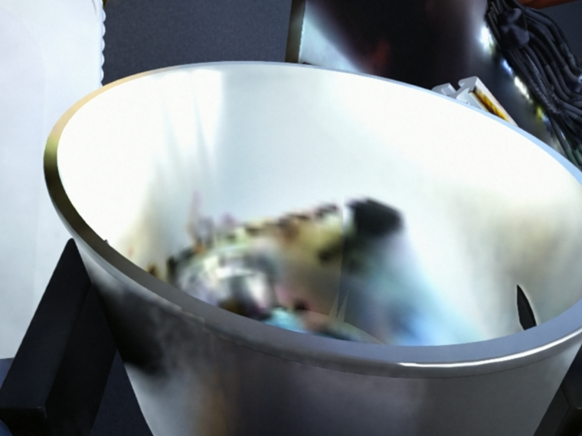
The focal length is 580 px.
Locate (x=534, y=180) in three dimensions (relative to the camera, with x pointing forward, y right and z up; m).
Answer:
(0.092, 0.038, 0.006)

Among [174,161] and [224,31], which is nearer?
[174,161]

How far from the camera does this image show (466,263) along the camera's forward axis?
111mm

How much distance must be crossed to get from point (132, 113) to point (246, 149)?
2.7 cm

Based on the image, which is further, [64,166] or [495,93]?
[495,93]

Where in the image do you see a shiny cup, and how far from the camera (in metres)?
(375,197), 0.125 metres

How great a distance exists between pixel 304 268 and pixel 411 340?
3.0 cm

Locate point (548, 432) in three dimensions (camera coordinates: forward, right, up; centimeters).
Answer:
(8.6, 3.8, -3.2)

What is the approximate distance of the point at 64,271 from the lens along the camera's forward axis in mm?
97

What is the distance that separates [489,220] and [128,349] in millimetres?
65

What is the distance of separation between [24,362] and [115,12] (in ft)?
4.002

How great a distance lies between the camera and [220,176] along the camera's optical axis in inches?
5.15

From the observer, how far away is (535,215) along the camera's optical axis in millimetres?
92

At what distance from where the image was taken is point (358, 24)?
411mm

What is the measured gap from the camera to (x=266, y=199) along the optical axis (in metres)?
0.134

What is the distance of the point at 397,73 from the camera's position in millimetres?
436

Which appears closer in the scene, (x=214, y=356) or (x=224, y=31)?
(x=214, y=356)

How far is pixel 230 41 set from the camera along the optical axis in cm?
134.8
